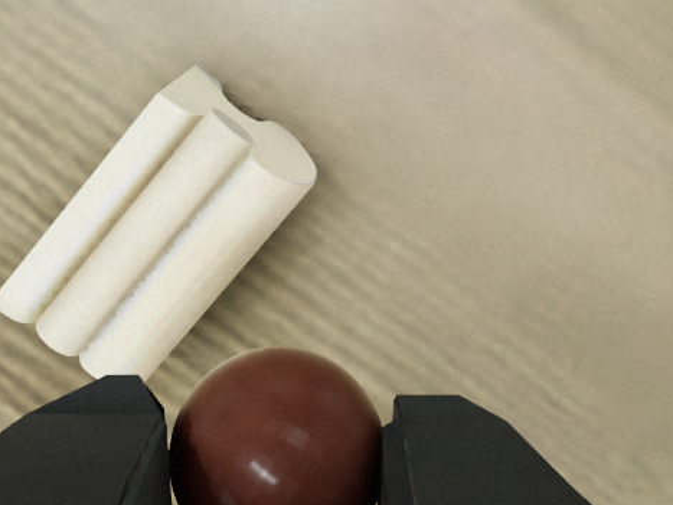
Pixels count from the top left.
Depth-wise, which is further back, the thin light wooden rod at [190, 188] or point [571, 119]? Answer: Point [571, 119].
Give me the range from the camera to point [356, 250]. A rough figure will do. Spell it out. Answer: Nineteen centimetres.
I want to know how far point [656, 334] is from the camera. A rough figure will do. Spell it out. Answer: Twenty centimetres.
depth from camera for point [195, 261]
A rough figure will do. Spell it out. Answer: Sixteen centimetres.
